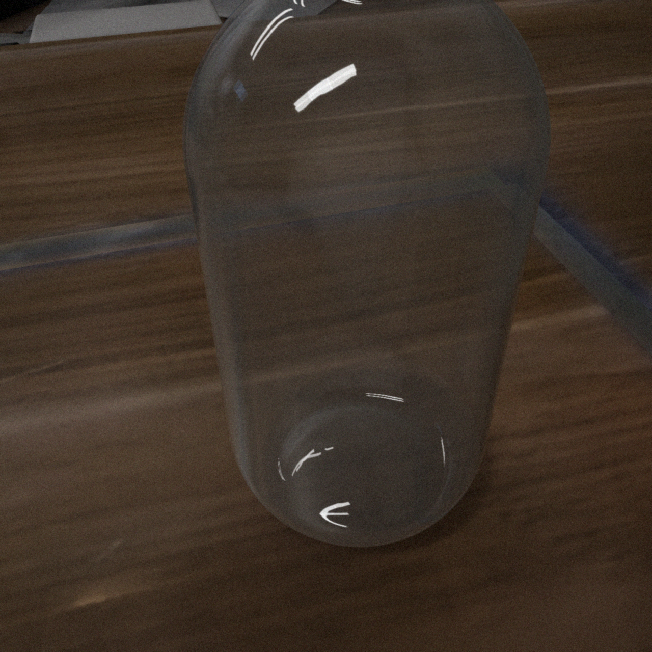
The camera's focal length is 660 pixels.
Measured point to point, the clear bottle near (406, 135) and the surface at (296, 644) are 10.8 centimeters apart.
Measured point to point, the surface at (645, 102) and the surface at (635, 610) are 29.1 centimeters apart.
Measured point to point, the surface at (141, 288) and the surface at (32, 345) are 4.1 centimeters apart.
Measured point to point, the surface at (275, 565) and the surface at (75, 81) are 33.2 centimeters apart.
